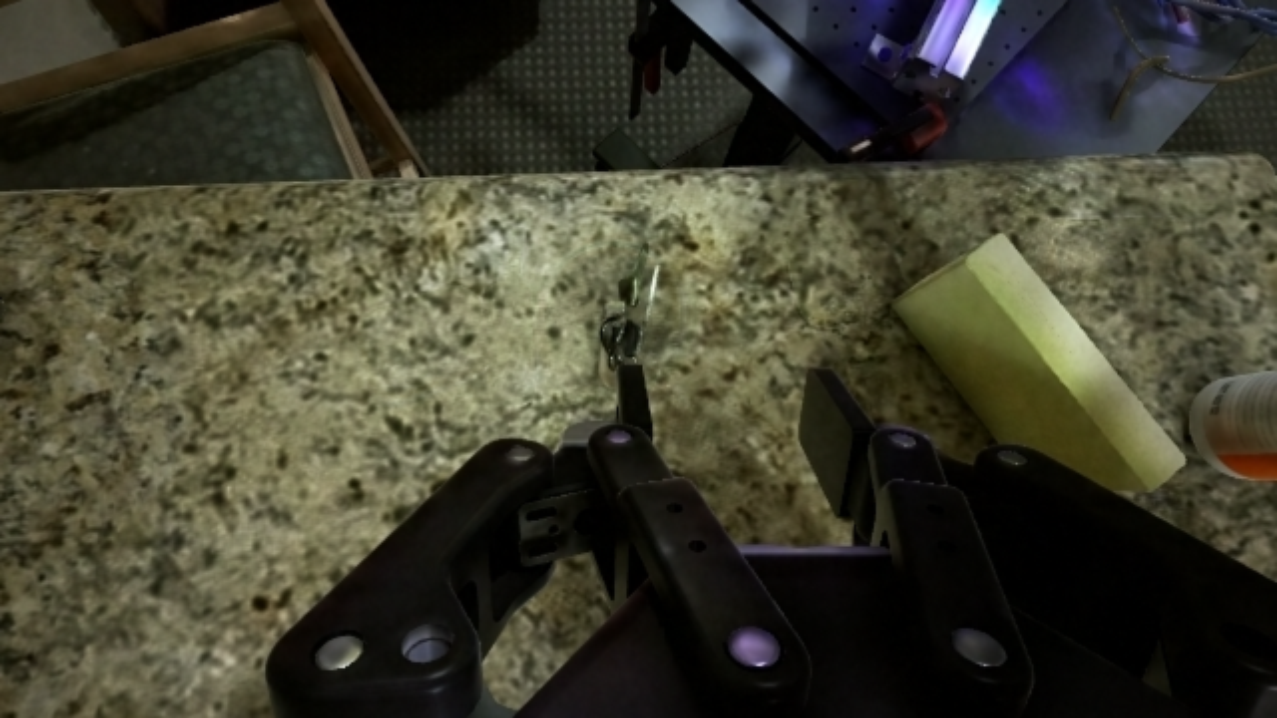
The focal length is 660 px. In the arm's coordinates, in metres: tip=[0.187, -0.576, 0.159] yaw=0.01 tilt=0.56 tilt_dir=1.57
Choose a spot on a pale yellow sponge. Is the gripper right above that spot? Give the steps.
Pale yellow sponge: pixel (1022, 389)
Spot straight below the gripper: (669, 429)
Error right in the picture ≈ 0.146 m
Error up in the picture ≈ 0.015 m
Picture right, in the arm's axes = (cos(yaw), sin(yaw)) = (cos(0.01), sin(0.01)) = (1.000, 0.010)
Picture up, in the arm's axes = (-sin(yaw), cos(yaw)) = (-0.010, 1.000)
Move = error right · picture right + error up · picture up = 0.146 · (1.000, 0.010) + 0.015 · (-0.010, 1.000) = (0.146, 0.016) m
Target = tip + move = (0.187, -0.576) + (0.146, 0.016) = (0.333, -0.560) m
Length of the move = √(0.146² + 0.016²) = 0.147 m
Lined up (within 0.02 m)? 0.147 ≥ 0.02, so no
